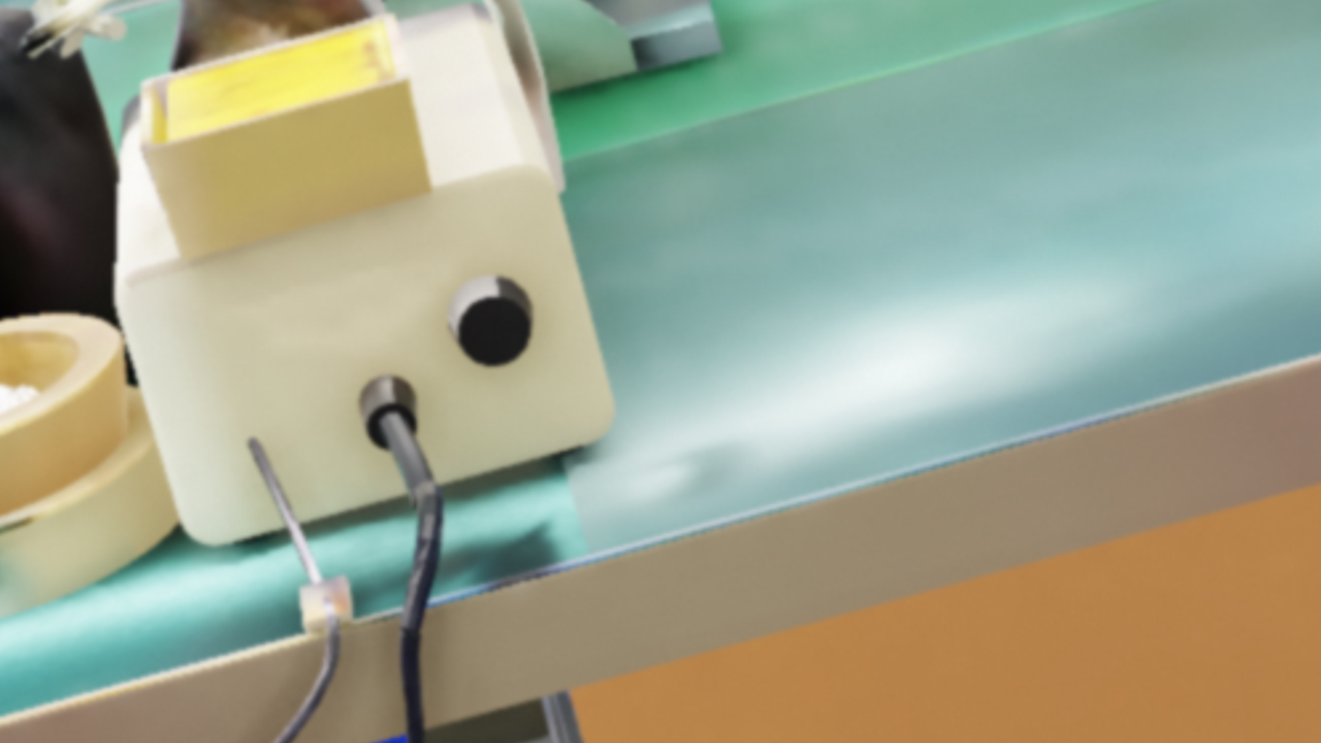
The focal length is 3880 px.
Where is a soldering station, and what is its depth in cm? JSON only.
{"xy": [468, 333], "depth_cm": 97.2}
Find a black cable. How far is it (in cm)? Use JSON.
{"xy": [423, 579], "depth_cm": 92.8}
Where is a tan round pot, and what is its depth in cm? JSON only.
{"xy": [54, 465], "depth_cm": 101.1}
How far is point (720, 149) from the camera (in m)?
1.215
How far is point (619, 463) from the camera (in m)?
0.991
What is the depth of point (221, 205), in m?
0.968
